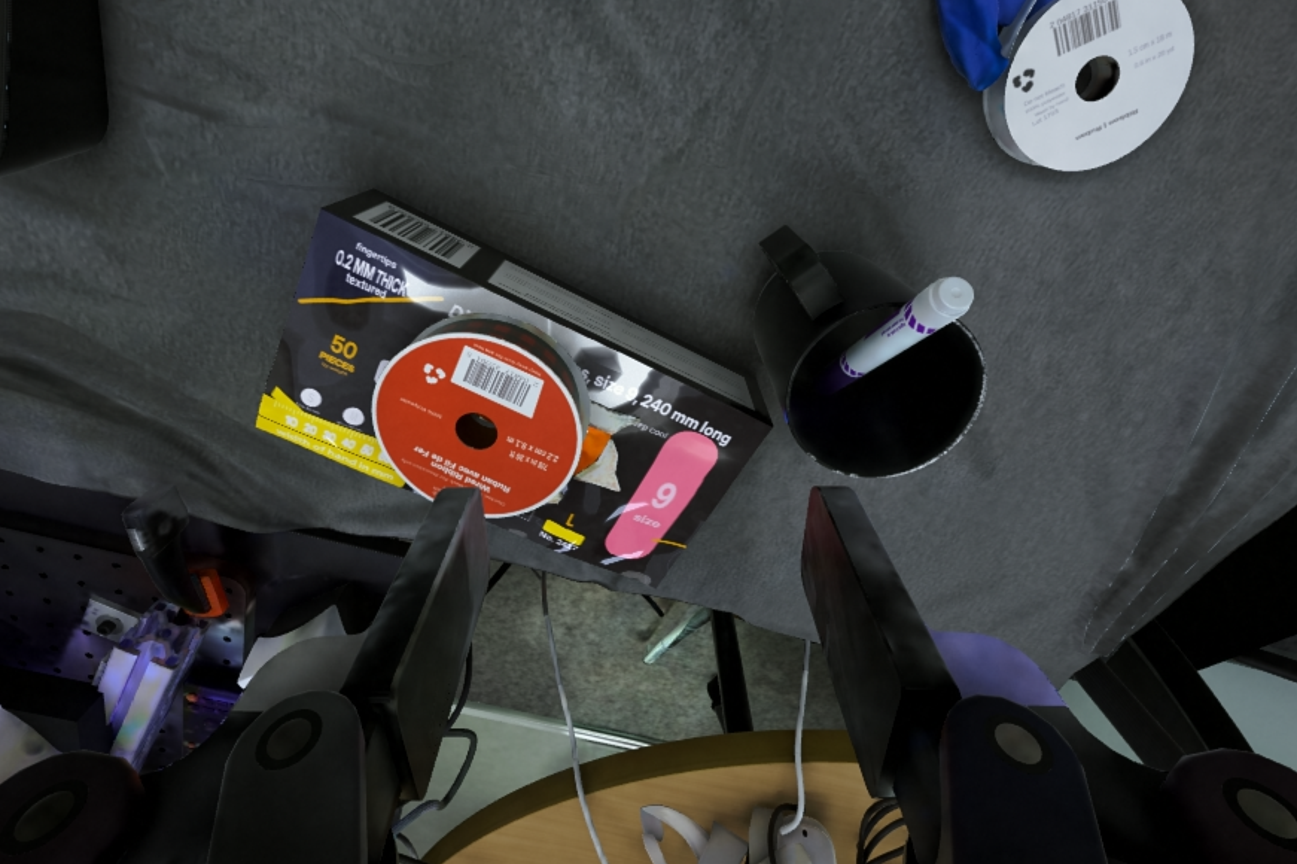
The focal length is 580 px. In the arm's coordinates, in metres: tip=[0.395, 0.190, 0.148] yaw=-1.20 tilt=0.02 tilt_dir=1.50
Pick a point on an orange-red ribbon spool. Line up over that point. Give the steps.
Orange-red ribbon spool: pixel (533, 405)
Spot straight below the gripper: (643, 233)
Error right in the picture ≈ -0.050 m
Error up in the picture ≈ -0.059 m
Picture right, in the arm's axes = (cos(yaw), sin(yaw)) = (cos(-1.20), sin(-1.20)) = (0.362, -0.932)
Picture up, in the arm's axes = (-sin(yaw), cos(yaw)) = (0.932, 0.362)
Move = error right * picture right + error up * picture up = -0.050 * (0.362, -0.932) + (-0.059) * (0.932, 0.362) = (-0.073, 0.025) m
Goal = tip + move = (0.395, 0.190) + (-0.073, 0.025) = (0.322, 0.215) m
Length of the move = sqrt((-0.073)^2 + 0.025^2) = 0.077 m
Already lined up (within 0.02 m)? 0.077 >= 0.02, so no
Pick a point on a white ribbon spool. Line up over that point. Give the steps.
White ribbon spool: pixel (1117, 30)
Spot straight below the gripper: (643, 233)
Error right in the picture ≈ 0.212 m
Error up in the picture ≈ 0.098 m
Picture right, in the arm's axes = (cos(yaw), sin(yaw)) = (cos(-1.20), sin(-1.20)) = (0.362, -0.932)
Picture up, in the arm's axes = (-sin(yaw), cos(yaw)) = (0.932, 0.362)
Move = error right * picture right + error up * picture up = 0.212 * (0.362, -0.932) + 0.098 * (0.932, 0.362) = (0.168, -0.162) m
Goal = tip + move = (0.395, 0.190) + (0.168, -0.162) = (0.563, 0.028) m
Length of the move = sqrt(0.168^2 + (-0.162)^2) = 0.233 m
Already lined up (within 0.02 m)? 0.233 >= 0.02, so no
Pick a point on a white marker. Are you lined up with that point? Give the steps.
White marker: pixel (950, 295)
Spot straight below the gripper: (643, 233)
Error right in the picture ≈ 0.100 m
Error up in the picture ≈ 0.011 m (measured parallel to the ground, though from here the point appears below the landing spot)
Picture right, in the arm's axes = (cos(yaw), sin(yaw)) = (cos(-1.20), sin(-1.20)) = (0.362, -0.932)
Picture up, in the arm's axes = (-sin(yaw), cos(yaw)) = (0.932, 0.362)
Move = error right * picture right + error up * picture up = 0.100 * (0.362, -0.932) + 0.011 * (0.932, 0.362) = (0.046, -0.089) m
Goal = tip + move = (0.395, 0.190) + (0.046, -0.089) = (0.441, 0.101) m
Length of the move = sqrt(0.046^2 + (-0.089)^2) = 0.100 m
Lined up (within 0.02 m)? 0.100 >= 0.02, so no
